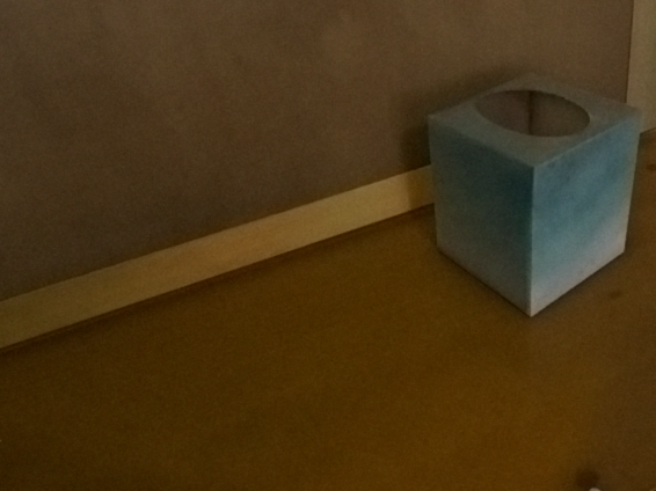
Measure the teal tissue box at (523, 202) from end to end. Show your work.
Real span ≈ 18.5 cm
Edges: (510, 303), (540, 75)
Apparent span = √((540 - 510)² + (303 - 75)²) = 230 px
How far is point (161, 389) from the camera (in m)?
0.411
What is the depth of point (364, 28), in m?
0.463
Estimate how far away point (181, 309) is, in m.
0.479
